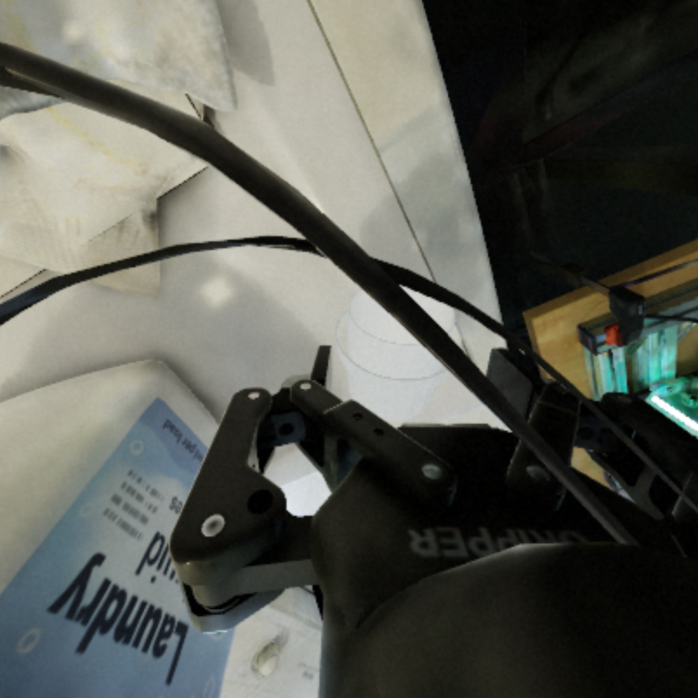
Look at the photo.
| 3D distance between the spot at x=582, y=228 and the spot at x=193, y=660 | 1574 mm |
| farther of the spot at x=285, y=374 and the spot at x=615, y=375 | the spot at x=615, y=375 |
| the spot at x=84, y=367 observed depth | 223 mm |
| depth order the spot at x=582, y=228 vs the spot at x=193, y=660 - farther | the spot at x=582, y=228 |
